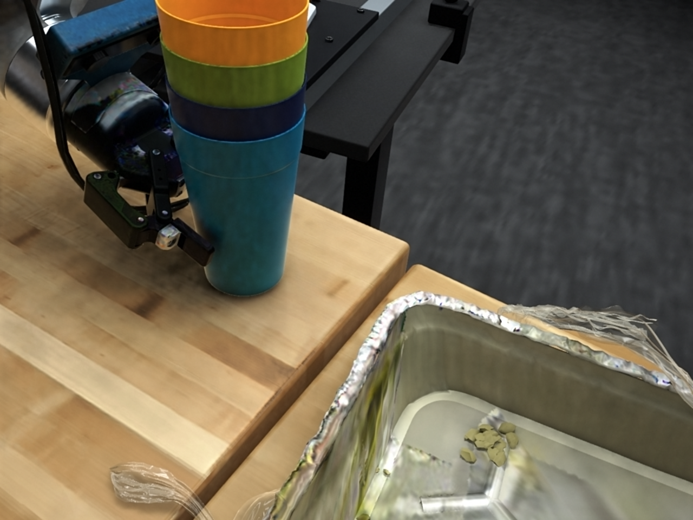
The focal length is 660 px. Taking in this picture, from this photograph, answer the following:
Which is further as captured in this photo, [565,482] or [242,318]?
[242,318]

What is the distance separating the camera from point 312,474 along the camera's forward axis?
0.351 meters

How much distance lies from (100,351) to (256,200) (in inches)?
6.38

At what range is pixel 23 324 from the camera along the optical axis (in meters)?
0.505

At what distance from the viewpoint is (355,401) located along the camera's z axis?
39.4 centimetres

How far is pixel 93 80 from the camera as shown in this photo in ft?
1.638

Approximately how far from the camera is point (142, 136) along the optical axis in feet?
1.724

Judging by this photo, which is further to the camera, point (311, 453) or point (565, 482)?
point (565, 482)

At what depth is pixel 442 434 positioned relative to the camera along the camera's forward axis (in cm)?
45.7

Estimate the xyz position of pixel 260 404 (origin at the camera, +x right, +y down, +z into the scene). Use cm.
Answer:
(-6.1, 10.2, 46.6)

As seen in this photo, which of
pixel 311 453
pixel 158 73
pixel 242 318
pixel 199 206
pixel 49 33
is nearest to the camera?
pixel 311 453

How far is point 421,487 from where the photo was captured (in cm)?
42.6

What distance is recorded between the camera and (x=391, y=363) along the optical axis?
44.4 centimetres

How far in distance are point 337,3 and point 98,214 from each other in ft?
2.329

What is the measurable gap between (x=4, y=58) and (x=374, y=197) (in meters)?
0.797

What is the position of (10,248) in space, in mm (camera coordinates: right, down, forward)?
(-287, -10, 567)

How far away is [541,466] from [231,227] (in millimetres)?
271

